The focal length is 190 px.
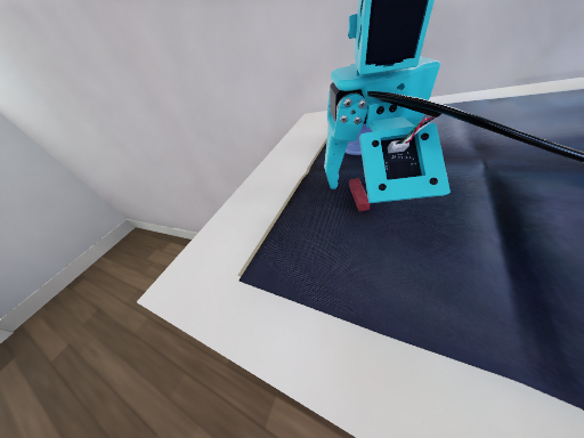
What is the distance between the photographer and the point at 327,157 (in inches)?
6.85

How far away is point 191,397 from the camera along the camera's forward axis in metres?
0.736

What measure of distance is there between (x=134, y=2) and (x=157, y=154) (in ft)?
1.592

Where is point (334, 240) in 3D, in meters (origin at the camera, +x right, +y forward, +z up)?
(0.041, 0.183, -0.020)

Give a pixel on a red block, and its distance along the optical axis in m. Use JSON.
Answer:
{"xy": [357, 193], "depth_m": 0.203}

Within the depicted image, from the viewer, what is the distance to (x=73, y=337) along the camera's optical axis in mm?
1051

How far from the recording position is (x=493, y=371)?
10.0 cm

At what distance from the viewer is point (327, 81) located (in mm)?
405

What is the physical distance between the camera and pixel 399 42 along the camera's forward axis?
0.097 meters

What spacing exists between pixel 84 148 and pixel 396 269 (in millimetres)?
1510

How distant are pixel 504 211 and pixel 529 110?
21.9 centimetres

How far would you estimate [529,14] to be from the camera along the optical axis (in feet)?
0.868

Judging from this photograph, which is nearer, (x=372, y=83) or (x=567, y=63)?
(x=372, y=83)

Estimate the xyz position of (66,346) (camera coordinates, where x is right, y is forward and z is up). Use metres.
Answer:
(-1.203, 1.021, -0.679)

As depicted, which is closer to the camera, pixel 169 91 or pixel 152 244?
pixel 169 91

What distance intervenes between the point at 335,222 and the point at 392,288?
79mm

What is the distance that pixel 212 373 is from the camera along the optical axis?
775 mm

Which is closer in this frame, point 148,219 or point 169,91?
point 169,91
